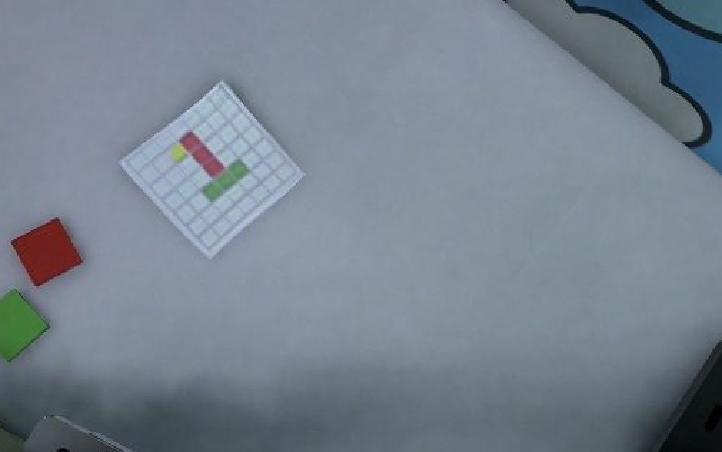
The distance of point column 551, row 414 from the red square tile seen at column 45, row 258 is about 264mm.
The red square tile seen at column 45, row 258 sits 435mm from the camera.
From the viewpoint of this photo, point column 249, row 189 is 459mm away.
Point column 398, row 75 is at a depth of 482mm.
The estimated depth of the pattern card seen at column 206, row 195 from the camera is 456mm.
